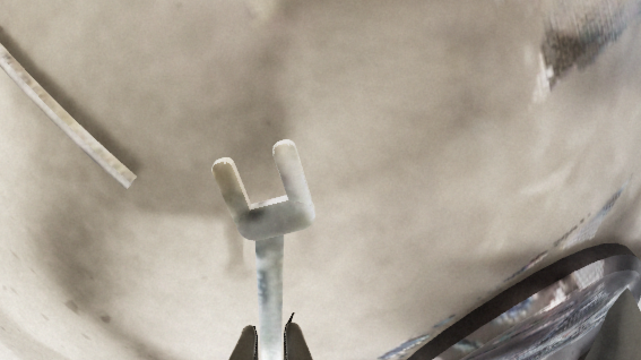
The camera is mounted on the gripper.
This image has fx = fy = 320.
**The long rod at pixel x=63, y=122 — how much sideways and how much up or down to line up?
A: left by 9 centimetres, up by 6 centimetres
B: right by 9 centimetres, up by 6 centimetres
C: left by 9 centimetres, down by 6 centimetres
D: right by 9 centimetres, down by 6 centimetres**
A

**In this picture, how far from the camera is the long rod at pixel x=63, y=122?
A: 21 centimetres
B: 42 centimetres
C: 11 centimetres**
C

